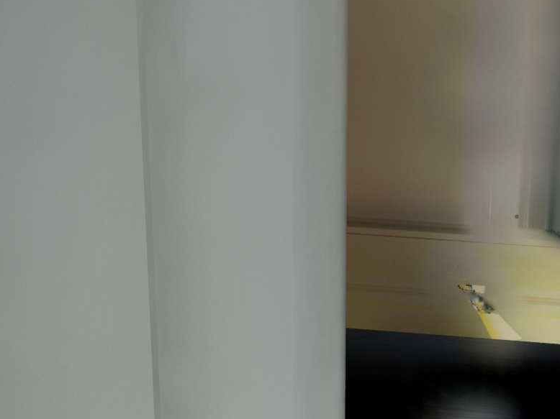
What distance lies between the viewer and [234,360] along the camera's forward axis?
11.647ft

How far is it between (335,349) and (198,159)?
0.935 meters

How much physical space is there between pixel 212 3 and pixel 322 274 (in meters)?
0.839

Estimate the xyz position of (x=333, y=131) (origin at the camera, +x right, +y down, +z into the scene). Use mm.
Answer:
(116, -169, 3889)

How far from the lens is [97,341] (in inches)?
138.85

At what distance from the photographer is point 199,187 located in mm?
3402

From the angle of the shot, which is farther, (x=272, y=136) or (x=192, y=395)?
(x=192, y=395)

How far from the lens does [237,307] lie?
3498 mm

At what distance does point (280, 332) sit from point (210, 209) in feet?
0.947

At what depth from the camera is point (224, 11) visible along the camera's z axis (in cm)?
324.3

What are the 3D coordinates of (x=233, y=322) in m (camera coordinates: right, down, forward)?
(-0.091, 0.222, 3.513)

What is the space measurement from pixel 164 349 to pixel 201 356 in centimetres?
7.6

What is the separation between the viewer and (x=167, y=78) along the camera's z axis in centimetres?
331.9

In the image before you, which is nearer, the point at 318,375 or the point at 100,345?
the point at 100,345

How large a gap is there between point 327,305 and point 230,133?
75.0 centimetres

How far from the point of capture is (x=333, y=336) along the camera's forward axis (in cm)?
412.2

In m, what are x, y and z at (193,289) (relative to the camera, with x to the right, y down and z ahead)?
(-0.169, 0.157, 3.498)

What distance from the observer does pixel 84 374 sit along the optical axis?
3.565 metres

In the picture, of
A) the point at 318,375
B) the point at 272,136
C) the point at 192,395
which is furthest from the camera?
the point at 318,375

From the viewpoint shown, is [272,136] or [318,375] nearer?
[272,136]

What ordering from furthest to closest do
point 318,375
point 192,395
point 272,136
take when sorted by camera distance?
point 318,375, point 192,395, point 272,136

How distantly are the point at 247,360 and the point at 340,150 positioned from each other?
670 millimetres

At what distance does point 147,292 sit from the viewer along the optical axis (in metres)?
3.460
